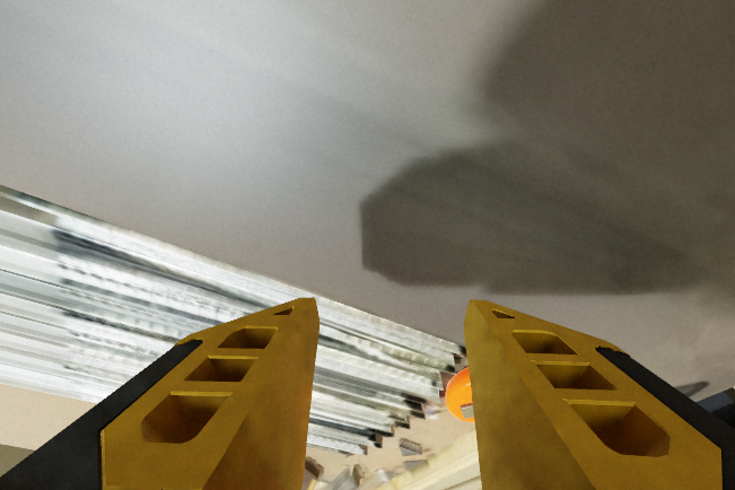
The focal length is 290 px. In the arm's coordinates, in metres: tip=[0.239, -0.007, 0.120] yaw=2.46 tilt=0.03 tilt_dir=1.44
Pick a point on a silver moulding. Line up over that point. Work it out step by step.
Silver moulding: at (8, 355)
Spot straight below the gripper: (389, 237)
Error right in the image: about -0.296 m
Error up in the image: about -0.124 m
Image right, in the arm's axes = (cos(yaw), sin(yaw)) = (cos(2.46), sin(2.46)) = (-0.777, 0.630)
Image up, in the arm's axes = (-sin(yaw), cos(yaw)) = (-0.630, -0.777)
Move = error right * image right + error up * image up = -0.296 * (-0.777, 0.630) + (-0.124) * (-0.630, -0.777) = (0.308, -0.090) m
Goal = tip + move = (0.239, -0.007) + (0.308, -0.090) = (0.547, -0.097) m
Length of the move = sqrt(0.308^2 + (-0.090)^2) = 0.321 m
Lined up before moving (within 0.02 m)? 0.321 >= 0.02, so no
